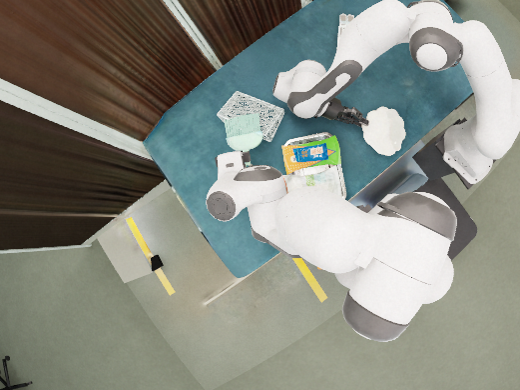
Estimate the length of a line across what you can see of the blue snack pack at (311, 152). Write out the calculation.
Physical size ≈ 11.1 cm
Endpoints: (294, 155), (327, 151)
Apparent size = sqrt((327 - 294)^2 + (155 - 151)^2) = 33 px
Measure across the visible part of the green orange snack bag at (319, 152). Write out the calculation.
Physical size ≈ 19.6 cm
Endpoints: (284, 160), (340, 149)
Apparent size = sqrt((340 - 284)^2 + (160 - 149)^2) = 57 px
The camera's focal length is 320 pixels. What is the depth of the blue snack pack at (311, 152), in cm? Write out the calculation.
Depth = focal length * physical size / apparent size = 320 * 11.1 / 33 = 107.6 cm
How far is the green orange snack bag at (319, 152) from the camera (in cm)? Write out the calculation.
Depth = focal length * physical size / apparent size = 320 * 19.6 / 57 = 110.0 cm
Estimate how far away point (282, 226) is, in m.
0.49
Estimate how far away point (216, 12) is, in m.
1.09
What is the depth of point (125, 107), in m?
1.03
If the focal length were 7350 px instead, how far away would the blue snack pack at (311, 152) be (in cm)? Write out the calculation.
Depth = focal length * physical size / apparent size = 7350 * 11.1 / 33 = 2472.3 cm
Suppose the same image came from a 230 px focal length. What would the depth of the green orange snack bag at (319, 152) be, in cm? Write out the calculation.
Depth = focal length * physical size / apparent size = 230 * 19.6 / 57 = 79.1 cm
